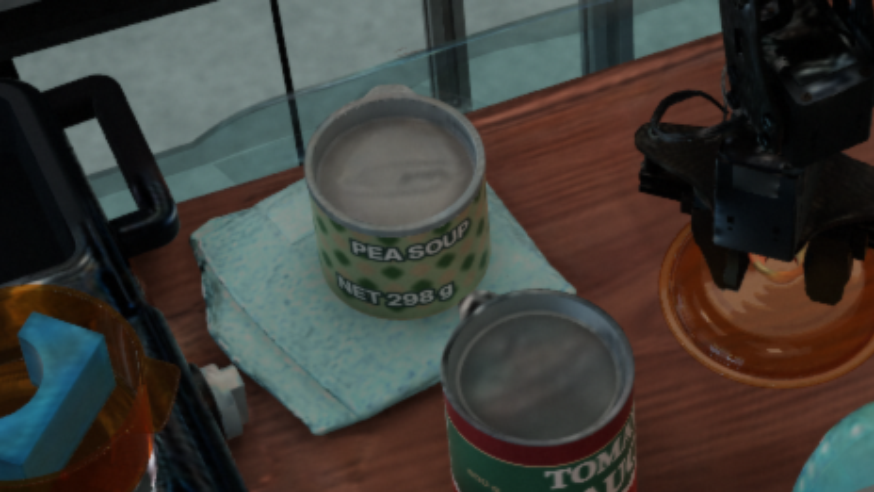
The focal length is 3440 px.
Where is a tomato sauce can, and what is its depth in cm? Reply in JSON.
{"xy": [582, 479], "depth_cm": 121.0}
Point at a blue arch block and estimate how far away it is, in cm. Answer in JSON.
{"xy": [64, 381], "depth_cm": 120.3}
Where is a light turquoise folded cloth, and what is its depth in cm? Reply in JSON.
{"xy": [242, 270], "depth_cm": 132.6}
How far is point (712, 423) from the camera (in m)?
1.294
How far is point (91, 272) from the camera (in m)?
1.283
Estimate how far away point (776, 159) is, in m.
1.136
